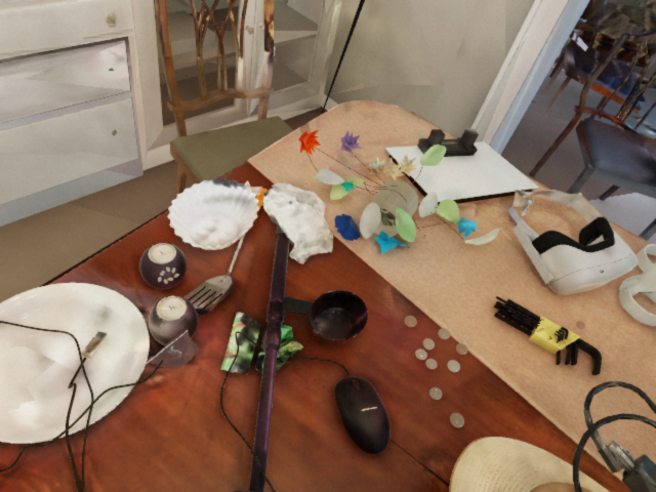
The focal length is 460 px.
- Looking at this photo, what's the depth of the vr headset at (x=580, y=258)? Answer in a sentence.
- The vr headset at (x=580, y=258) sits about 82.2 cm away.
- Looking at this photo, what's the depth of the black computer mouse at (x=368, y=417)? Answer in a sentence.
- The black computer mouse at (x=368, y=417) sits about 60.9 cm away.
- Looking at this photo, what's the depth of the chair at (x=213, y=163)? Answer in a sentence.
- The chair at (x=213, y=163) sits about 145.0 cm away.
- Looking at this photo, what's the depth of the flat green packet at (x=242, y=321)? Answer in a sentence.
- The flat green packet at (x=242, y=321) sits about 69.1 cm away.
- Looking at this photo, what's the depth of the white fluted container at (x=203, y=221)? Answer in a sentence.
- The white fluted container at (x=203, y=221) sits about 82.1 cm away.
